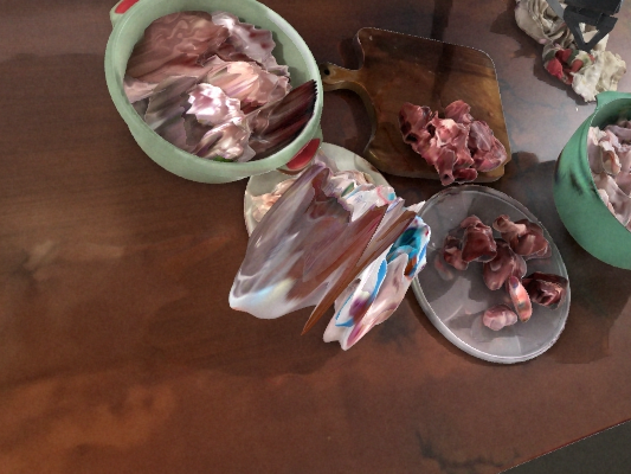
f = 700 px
Depth ordering question: the pale green tub at (x=289, y=161) in front of the green bowl at (x=592, y=228) relative to the camera?
(a) Yes (b) No
a
The raw meat at (x=253, y=78) is how far from the camera?
(a) 52.3in (b) 23.2in (c) 15.4in (d) 34.8in
d
Can you tell how far point (x=457, y=49) is from the camera?
(a) 12.5in (b) 24.3in (c) 47.1in
c
